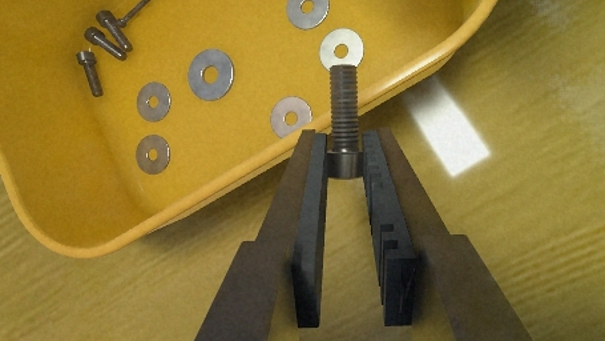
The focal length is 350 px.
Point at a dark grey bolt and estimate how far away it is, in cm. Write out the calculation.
Pixel: (105, 20)
Edges: (99, 12), (132, 48)
Apparent size = √((132 - 99)² + (48 - 12)²) = 49 px
Physical size ≈ 2.9 cm
Depth = focal length · physical size / apparent size = 350 · 2.9 / 49 = 20.7 cm
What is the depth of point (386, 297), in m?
0.048
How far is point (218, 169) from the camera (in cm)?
20.6
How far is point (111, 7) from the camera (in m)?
0.221
